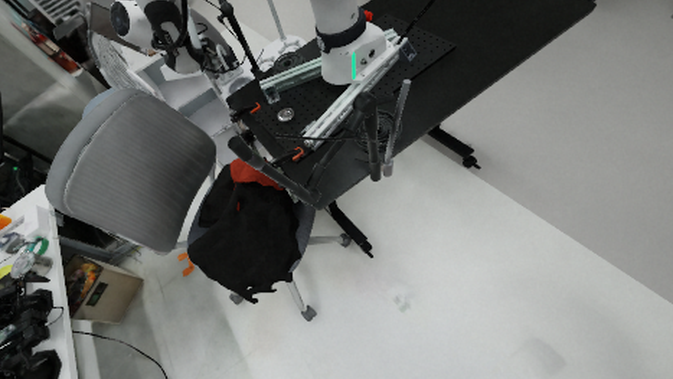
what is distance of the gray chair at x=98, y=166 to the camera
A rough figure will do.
28 in
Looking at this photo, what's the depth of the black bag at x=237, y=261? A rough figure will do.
29 in
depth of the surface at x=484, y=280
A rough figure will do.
50 in
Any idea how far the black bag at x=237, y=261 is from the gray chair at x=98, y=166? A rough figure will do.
19 in
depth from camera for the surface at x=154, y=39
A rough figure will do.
22 in
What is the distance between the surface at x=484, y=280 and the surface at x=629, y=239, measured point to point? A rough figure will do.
24 in
